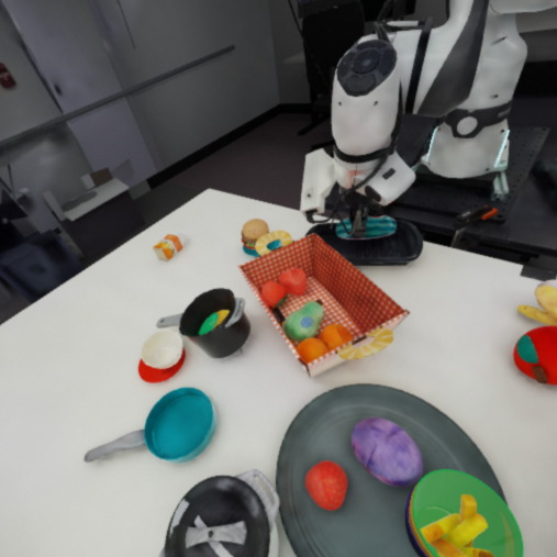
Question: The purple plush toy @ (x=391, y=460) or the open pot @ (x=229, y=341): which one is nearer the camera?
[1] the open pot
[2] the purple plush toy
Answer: [2]

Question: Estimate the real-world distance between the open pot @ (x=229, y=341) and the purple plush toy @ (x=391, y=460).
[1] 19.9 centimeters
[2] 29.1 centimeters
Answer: [2]

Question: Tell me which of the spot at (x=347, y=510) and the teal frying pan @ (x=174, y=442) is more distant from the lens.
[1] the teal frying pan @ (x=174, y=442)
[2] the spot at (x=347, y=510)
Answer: [1]

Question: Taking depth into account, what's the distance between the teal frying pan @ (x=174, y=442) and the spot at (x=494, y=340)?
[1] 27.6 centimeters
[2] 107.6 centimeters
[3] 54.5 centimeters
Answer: [3]

